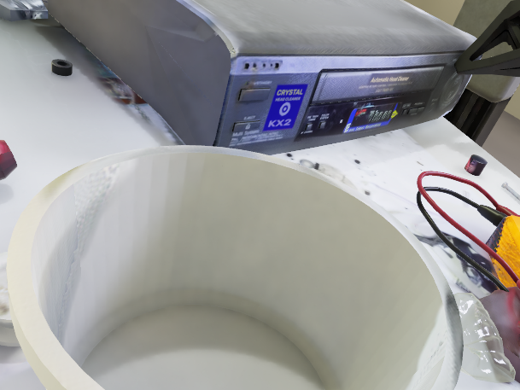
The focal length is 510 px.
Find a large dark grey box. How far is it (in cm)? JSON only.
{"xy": [300, 79], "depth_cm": 36.6}
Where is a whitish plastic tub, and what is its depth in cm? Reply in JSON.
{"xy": [181, 273], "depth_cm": 25.6}
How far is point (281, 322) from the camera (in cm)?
27.1
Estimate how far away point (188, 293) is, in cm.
26.5
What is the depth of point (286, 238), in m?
0.249
